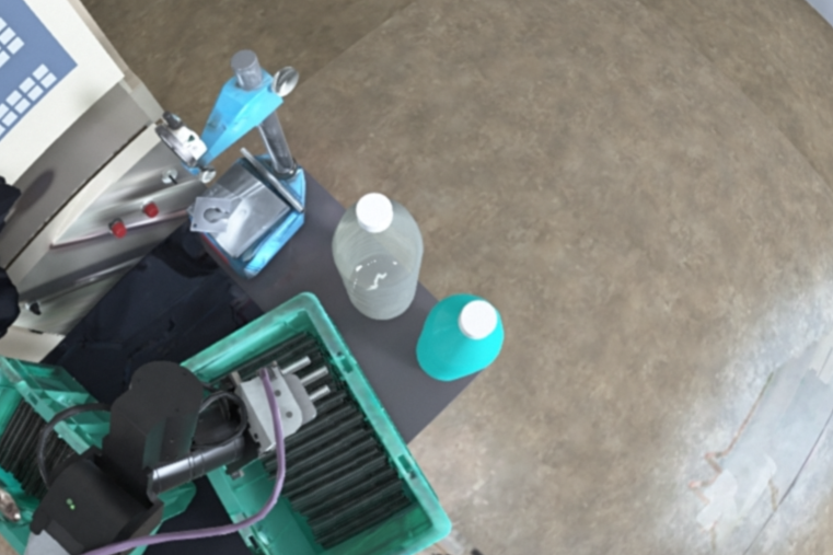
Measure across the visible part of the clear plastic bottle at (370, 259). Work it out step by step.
Actual size: about 8.8 cm
Opposite edges: (334, 262), (422, 256)
Apparent size = sqrt((422 - 334)^2 + (262 - 256)^2) = 88 px
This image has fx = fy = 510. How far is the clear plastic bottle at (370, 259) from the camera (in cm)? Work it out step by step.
Depth = focal length * actual size / apparent size = 510 * 8.8 / 88 = 51.0 cm
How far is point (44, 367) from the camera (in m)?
0.674
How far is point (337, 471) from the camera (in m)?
0.608
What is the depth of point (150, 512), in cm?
34.4
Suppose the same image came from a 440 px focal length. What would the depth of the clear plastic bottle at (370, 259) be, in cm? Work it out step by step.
Depth = focal length * actual size / apparent size = 440 * 8.8 / 88 = 44.0 cm
